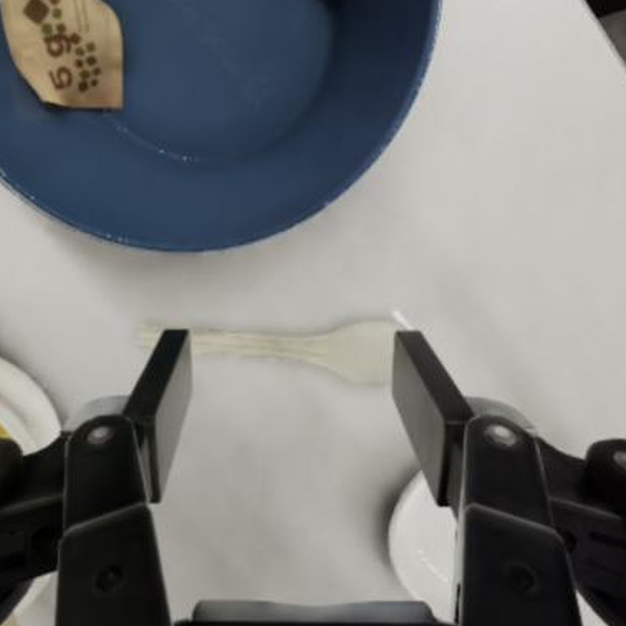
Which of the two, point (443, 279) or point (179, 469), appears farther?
point (179, 469)

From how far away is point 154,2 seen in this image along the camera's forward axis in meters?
0.16

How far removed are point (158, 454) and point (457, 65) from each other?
200 millimetres

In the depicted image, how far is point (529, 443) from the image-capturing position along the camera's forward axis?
0.290ft

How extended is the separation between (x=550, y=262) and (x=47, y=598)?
0.36 m

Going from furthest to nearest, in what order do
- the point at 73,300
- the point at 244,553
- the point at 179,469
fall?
the point at 244,553, the point at 179,469, the point at 73,300

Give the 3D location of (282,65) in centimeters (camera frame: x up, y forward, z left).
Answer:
(11.6, 17.7, 1.5)

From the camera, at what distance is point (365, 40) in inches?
6.08

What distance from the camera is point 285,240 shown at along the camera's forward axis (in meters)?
0.22

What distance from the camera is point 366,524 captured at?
30.1 cm

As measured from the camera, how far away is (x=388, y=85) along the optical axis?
0.14m

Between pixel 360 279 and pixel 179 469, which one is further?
pixel 179 469

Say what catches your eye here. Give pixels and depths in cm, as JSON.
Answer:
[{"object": "brown paper packet", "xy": [86, 32], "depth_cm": 14.8}, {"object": "spoon", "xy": [356, 351], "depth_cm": 24.1}]

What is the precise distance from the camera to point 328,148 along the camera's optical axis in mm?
162

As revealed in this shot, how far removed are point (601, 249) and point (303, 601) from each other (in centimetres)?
27.3

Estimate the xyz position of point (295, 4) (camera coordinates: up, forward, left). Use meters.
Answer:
(0.140, 0.165, 0.008)

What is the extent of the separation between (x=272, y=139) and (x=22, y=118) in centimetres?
10.5

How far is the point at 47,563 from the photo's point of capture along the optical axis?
8.4cm
